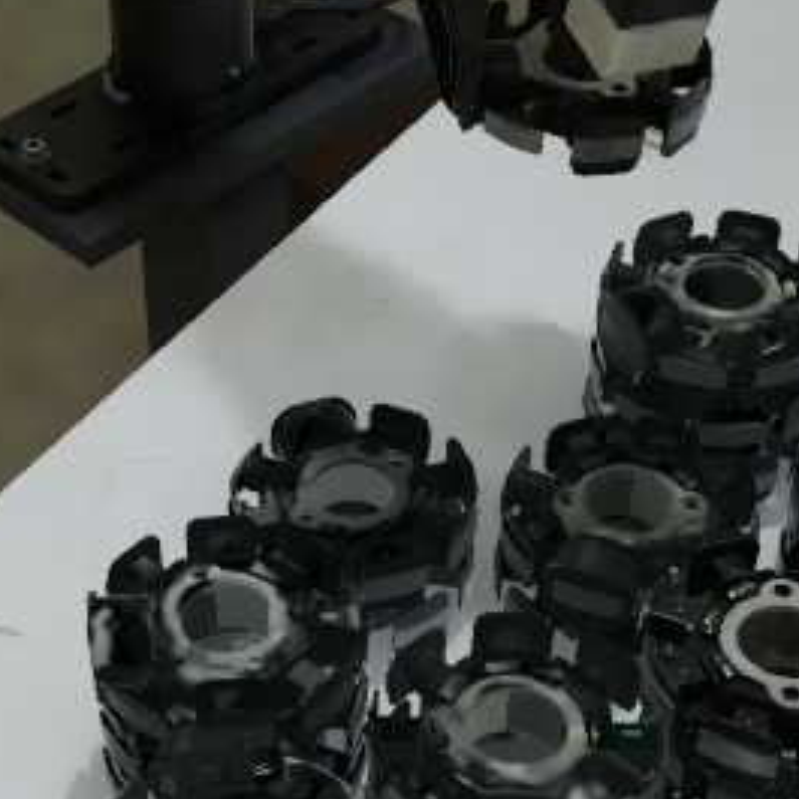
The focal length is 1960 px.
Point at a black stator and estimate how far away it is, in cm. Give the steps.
Location: (233, 571)
Edges: (87, 637), (367, 637)
Size in the image = 367 - 87 = 280 px
Real size ≈ 8.4 cm
Distance from the camera = focal length × real size / size in the image = 1960 × 8.4 / 280 = 58.8 cm
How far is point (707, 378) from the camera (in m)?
0.667
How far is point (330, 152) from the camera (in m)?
1.463
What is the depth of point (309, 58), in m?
0.894
